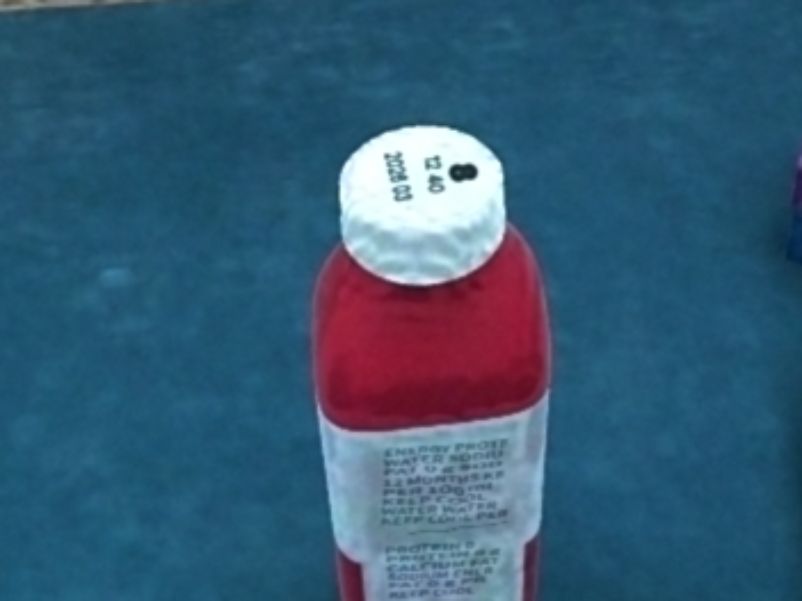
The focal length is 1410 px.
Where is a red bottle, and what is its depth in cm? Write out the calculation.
Location: (407, 380)
Opposite edges: (326, 475), (543, 448)
Apparent size = √((543 - 326)² + (475 - 448)²) = 219 px
True size ≈ 5.8 cm
Depth = focal length · true size / apparent size = 1410 · 5.8 / 219 = 37.3 cm
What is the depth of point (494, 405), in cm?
35.5
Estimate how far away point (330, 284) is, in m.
0.357
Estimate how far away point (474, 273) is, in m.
0.341
